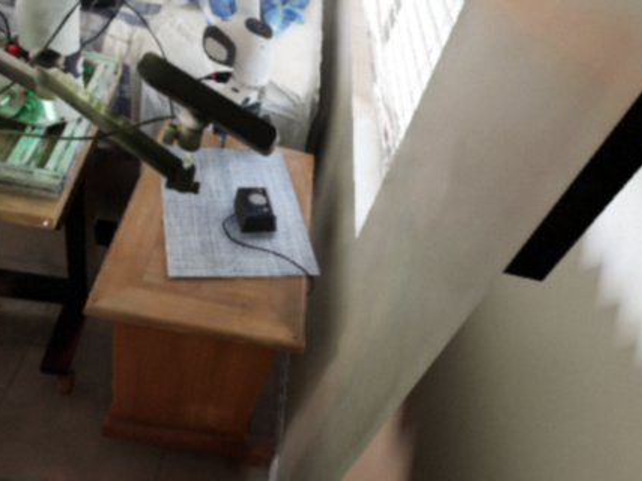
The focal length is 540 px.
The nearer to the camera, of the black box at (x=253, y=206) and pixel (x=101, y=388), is the black box at (x=253, y=206).
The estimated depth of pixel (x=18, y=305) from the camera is 5.4 feet.
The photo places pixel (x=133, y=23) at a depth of 5.5 feet.
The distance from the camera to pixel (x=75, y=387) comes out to 5.0 feet.
